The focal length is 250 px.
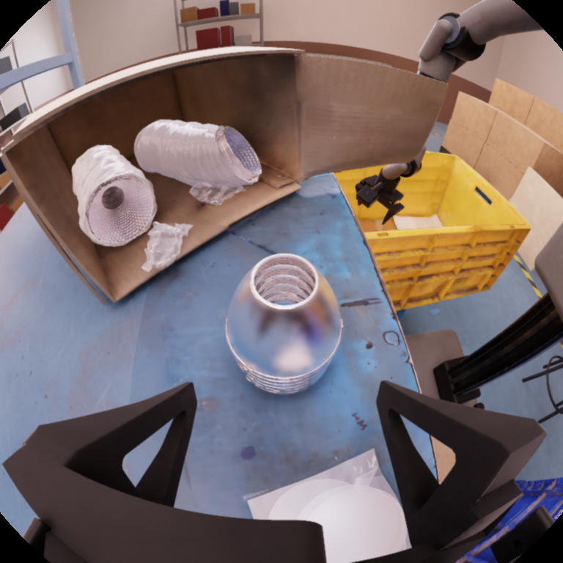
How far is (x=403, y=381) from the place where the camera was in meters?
0.166

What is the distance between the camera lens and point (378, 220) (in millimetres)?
897

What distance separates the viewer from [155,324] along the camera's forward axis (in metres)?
0.195

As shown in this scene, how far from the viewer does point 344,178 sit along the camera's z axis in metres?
0.757

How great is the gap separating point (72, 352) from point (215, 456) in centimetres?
16.6

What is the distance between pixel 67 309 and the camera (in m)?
0.200

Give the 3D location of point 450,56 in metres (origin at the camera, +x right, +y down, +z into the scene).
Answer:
(0.317, -0.422, 0.256)

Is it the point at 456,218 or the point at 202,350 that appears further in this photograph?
the point at 456,218

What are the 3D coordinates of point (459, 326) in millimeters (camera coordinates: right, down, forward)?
(912, 231, 1049)

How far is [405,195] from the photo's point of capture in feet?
2.688

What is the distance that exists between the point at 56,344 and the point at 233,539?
26.8cm

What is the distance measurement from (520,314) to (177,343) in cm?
182.5

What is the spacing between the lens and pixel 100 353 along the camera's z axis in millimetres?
175

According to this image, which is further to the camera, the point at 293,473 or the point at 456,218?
the point at 456,218

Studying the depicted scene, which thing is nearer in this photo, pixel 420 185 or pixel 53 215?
pixel 53 215

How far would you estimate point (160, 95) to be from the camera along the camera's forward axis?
0.343 metres

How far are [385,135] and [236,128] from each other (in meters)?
0.211

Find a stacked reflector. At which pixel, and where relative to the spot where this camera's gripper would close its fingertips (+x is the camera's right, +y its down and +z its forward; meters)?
[281,341], offset (-0.003, -0.026, 0.004)
